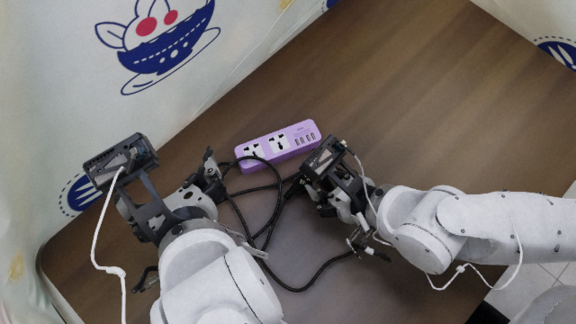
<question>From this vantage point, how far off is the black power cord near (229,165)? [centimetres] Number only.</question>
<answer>79.7</answer>
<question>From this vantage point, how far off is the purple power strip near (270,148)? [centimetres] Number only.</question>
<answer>83.2</answer>
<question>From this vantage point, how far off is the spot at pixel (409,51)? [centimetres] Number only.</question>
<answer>96.3</answer>
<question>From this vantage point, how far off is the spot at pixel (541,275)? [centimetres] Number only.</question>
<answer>152.2</answer>
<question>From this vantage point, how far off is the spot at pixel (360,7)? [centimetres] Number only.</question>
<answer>100.6</answer>
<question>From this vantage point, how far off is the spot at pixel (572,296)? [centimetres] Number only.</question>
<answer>58.6</answer>
